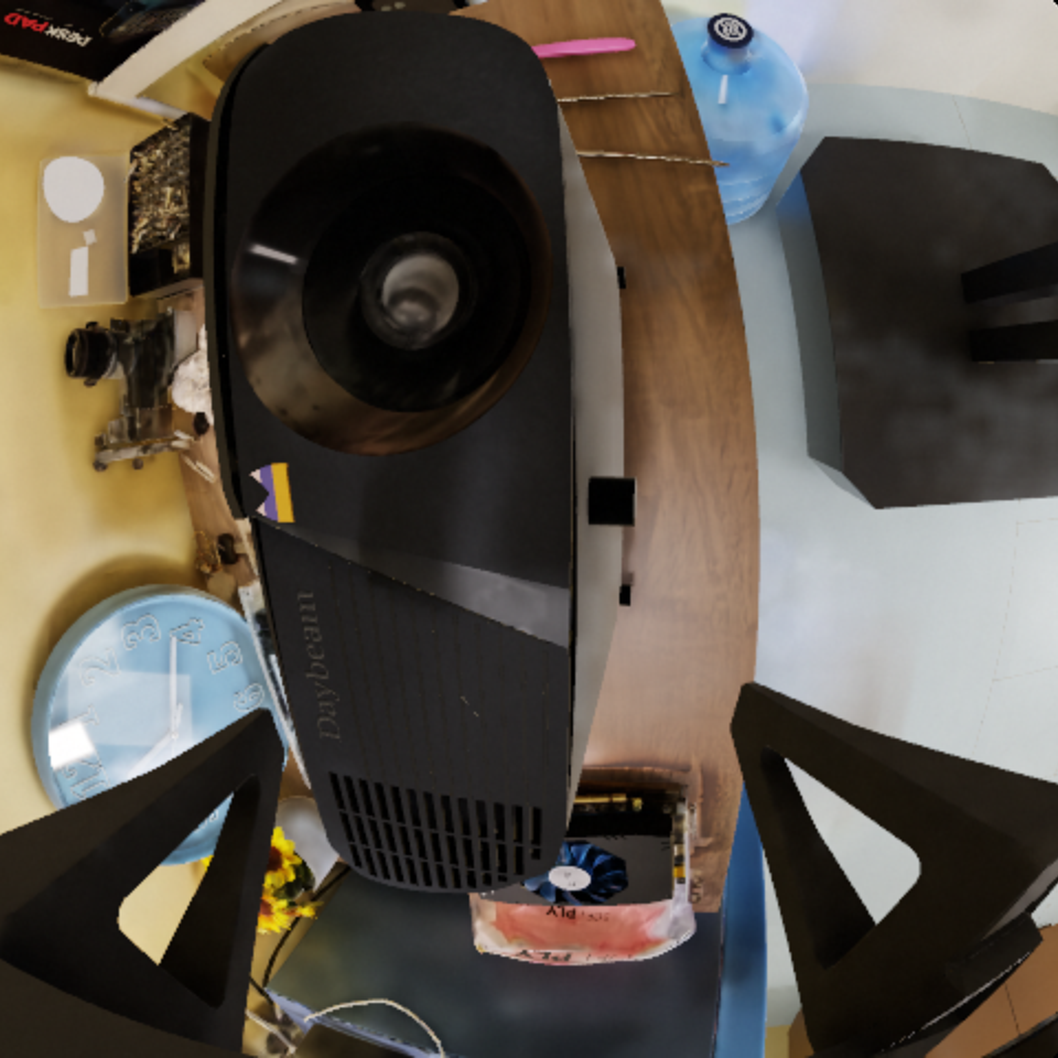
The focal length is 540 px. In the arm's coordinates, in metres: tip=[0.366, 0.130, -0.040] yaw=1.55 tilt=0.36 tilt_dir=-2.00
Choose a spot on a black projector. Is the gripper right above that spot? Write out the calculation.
Black projector: at (455, 646)
Spot straight below the gripper: (545, 655)
Offset right in the picture ~ -0.024 m
Offset up in the picture ~ 0.001 m
Picture right, in the arm's axes = (cos(yaw), sin(yaw)) = (cos(1.55), sin(1.55)) = (0.021, 1.000)
Picture up, in the arm's axes = (-sin(yaw), cos(yaw)) = (-1.000, 0.021)
Move = offset right * picture right + offset up * picture up = -0.024 * (0.021, 1.000) + 0.001 * (-1.000, 0.021) = (-0.002, -0.024) m
Goal = tip + move = (0.366, 0.130) + (-0.002, -0.024) = (0.364, 0.106) m
Length of the move = sqrt((-0.002)**2 + (-0.024)**2) = 0.024 m
Lined up (within 0.02 m)? 0.024 >= 0.02, so no
